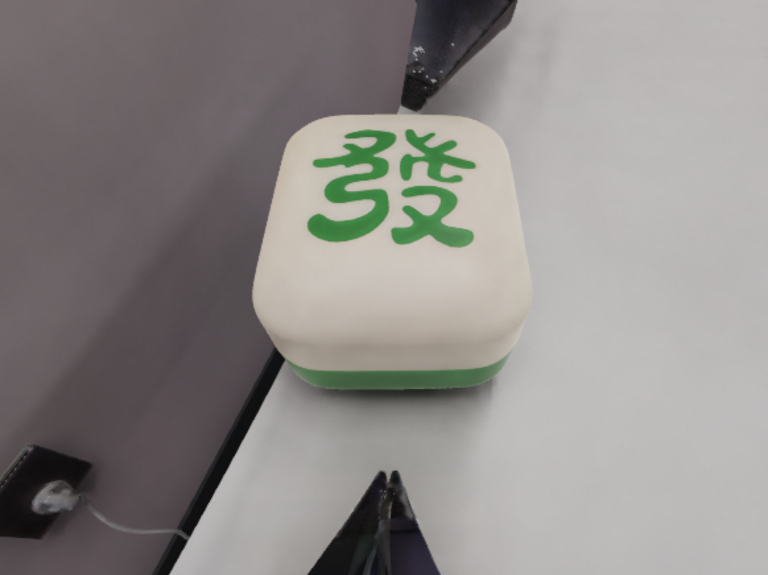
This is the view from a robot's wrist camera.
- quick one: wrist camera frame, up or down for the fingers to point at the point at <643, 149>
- up
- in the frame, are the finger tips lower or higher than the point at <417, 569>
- higher
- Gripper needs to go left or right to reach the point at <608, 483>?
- right
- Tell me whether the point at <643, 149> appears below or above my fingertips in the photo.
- above
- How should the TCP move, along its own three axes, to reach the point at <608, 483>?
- right 75 mm, down 31 mm, forward 28 mm
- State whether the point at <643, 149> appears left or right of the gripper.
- right
